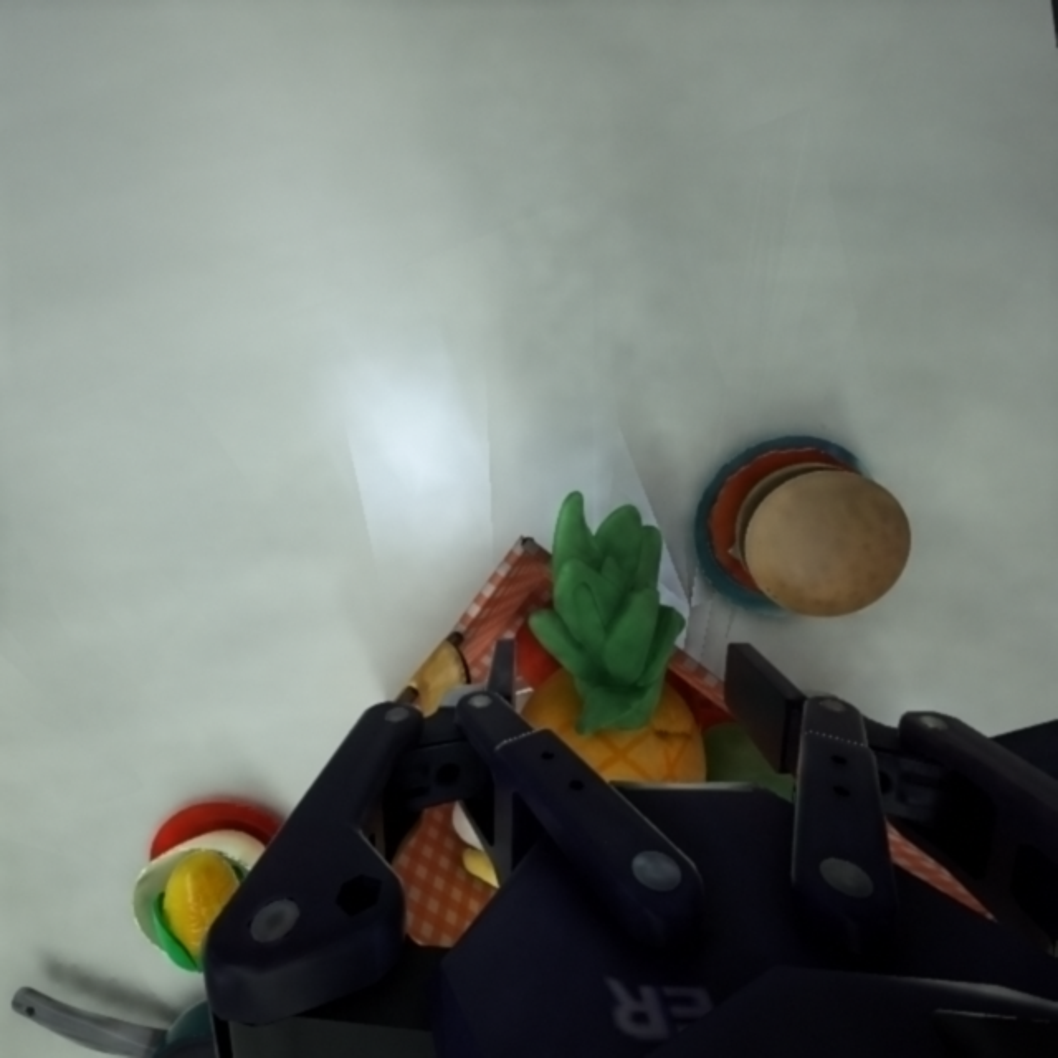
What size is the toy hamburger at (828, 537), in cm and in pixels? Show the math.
Real size ≈ 6.6 cm
Edges: (828, 471), (828, 616)
Size in the image = 616 − 471 = 145 px
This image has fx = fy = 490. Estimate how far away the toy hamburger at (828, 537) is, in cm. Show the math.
Depth = focal length × real size / size in the image = 490 × 6.6 / 145 = 22.3 cm
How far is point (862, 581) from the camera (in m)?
0.212
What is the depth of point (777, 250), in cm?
25.2
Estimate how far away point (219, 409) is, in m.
0.269
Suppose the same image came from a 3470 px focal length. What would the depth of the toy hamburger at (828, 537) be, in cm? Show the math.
Depth = focal length × real size / size in the image = 3470 × 6.6 / 145 = 157.9 cm
